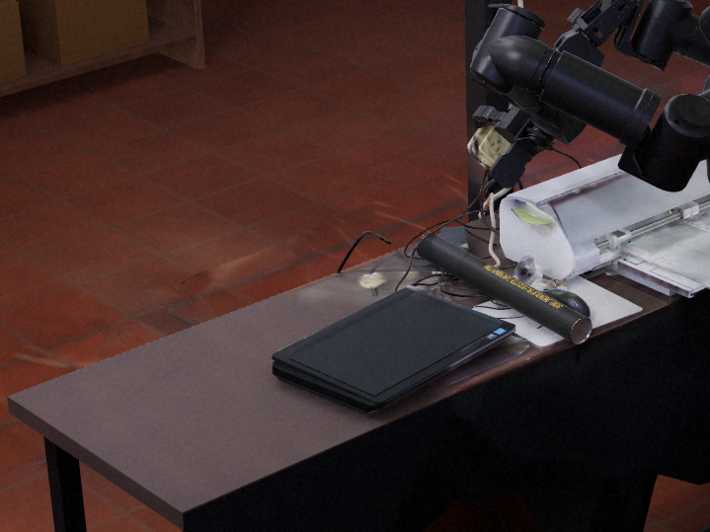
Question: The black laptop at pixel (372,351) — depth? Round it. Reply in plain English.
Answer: Around 11 feet.

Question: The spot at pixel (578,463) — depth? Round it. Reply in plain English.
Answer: About 12 feet from the camera.

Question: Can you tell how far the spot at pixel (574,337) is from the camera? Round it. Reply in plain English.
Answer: 12 feet from the camera.

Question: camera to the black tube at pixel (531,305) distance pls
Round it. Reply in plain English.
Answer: Roughly 12 feet.

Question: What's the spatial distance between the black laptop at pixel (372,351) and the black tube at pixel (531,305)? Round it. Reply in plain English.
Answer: I get 1 foot.

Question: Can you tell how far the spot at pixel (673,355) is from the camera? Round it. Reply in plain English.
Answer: Estimated at 12 feet.

